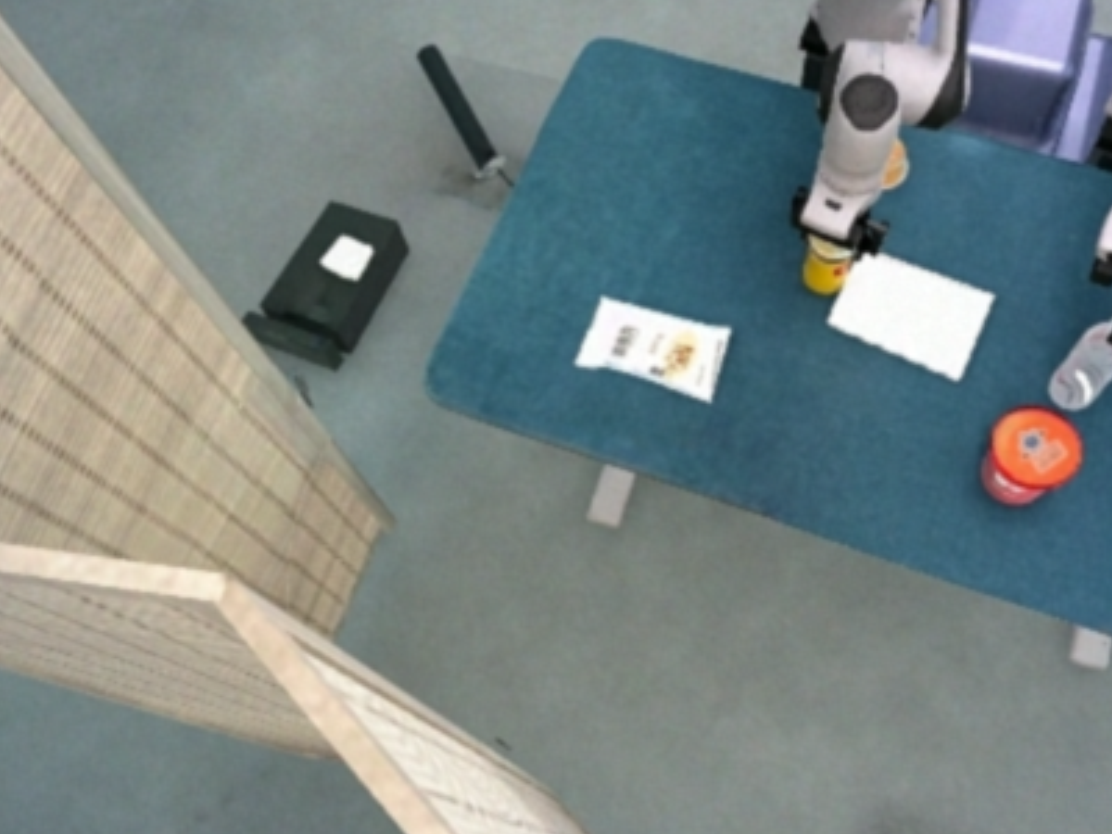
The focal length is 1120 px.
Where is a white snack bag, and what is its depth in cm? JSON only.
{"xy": [679, 357], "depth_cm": 166.5}
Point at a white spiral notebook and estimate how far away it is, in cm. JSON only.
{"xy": [890, 287], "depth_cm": 169.6}
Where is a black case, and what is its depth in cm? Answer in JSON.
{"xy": [298, 307], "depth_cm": 245.3}
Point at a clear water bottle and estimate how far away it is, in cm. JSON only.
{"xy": [1096, 362], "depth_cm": 144.6}
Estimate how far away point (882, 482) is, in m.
1.59
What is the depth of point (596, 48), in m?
1.89
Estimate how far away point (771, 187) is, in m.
1.78
